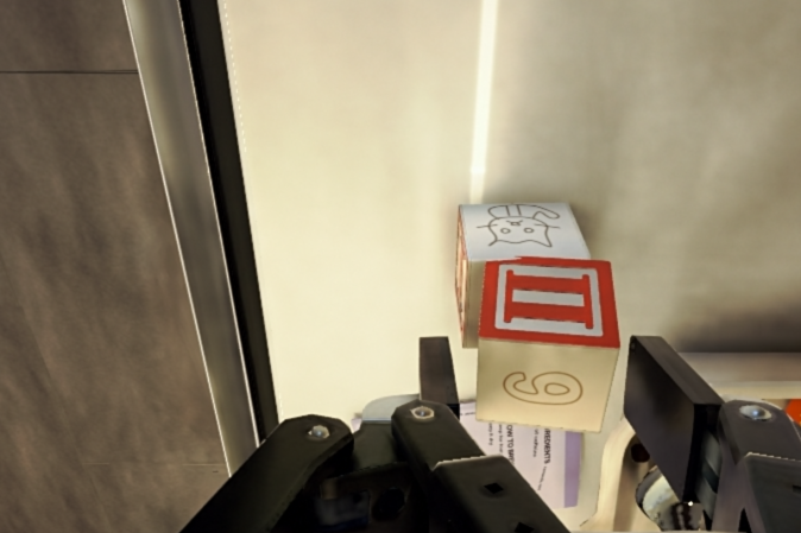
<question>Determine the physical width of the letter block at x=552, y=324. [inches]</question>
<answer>About 1.1 inches</answer>
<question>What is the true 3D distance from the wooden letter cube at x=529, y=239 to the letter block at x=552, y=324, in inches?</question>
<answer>About 1.2 inches</answer>
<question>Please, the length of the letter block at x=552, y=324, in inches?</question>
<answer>About 1.6 inches</answer>
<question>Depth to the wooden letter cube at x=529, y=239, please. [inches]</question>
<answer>About 6.8 inches</answer>
